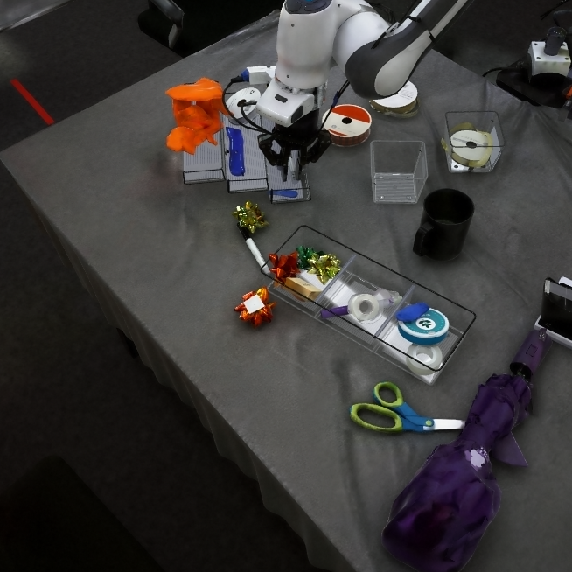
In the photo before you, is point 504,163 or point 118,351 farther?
point 118,351

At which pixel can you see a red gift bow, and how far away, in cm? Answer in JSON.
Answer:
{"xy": [282, 268], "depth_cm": 114.7}

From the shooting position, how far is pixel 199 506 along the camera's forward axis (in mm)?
1670

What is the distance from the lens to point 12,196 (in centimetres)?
233.4

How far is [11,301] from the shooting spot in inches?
81.32

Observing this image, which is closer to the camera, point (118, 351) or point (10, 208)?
point (118, 351)

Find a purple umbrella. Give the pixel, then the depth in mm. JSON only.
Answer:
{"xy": [430, 504], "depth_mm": 851}

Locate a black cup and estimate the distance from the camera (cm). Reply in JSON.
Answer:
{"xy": [455, 220], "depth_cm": 119.4}

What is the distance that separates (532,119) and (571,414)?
2.188 feet

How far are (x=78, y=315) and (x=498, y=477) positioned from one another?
4.668ft

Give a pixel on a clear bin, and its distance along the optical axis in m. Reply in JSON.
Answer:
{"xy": [457, 123], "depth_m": 1.327}

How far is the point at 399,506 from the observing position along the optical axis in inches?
35.42

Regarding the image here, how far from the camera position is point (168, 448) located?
1.764m

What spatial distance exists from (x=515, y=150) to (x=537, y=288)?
1.114 ft

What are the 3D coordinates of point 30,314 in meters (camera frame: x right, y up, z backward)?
(-0.768, -0.086, -2.034)

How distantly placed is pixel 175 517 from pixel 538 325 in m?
1.015

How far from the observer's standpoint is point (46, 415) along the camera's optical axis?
183.1 cm

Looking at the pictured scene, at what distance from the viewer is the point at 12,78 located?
107.60 inches

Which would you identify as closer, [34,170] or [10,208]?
[34,170]

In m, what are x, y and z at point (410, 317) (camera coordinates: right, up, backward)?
(0.196, -0.049, -1.074)

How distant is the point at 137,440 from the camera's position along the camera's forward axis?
70.09 inches
